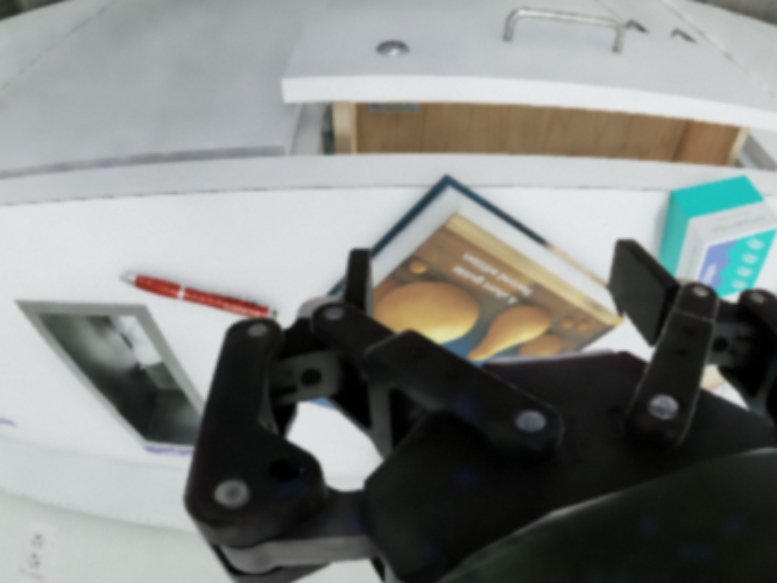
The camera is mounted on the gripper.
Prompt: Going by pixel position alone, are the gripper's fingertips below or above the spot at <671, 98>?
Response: below

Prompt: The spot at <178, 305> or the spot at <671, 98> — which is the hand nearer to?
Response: spot at <671, 98>

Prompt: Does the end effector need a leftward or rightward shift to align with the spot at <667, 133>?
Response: right

